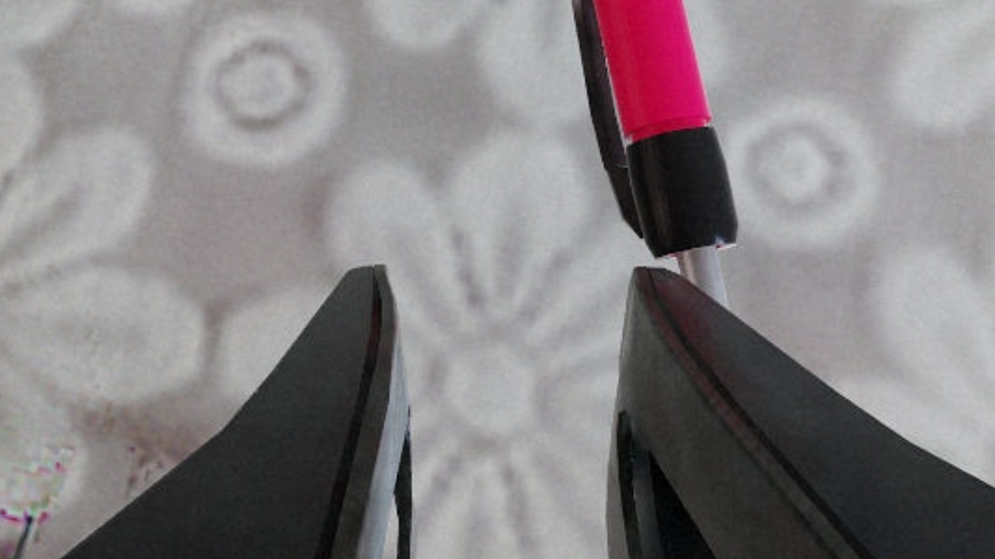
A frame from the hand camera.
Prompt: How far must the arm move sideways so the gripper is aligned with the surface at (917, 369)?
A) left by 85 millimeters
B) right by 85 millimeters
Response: B

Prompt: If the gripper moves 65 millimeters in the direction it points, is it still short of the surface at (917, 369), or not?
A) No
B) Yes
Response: B

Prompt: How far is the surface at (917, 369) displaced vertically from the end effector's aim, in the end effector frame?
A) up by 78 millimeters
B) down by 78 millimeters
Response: B

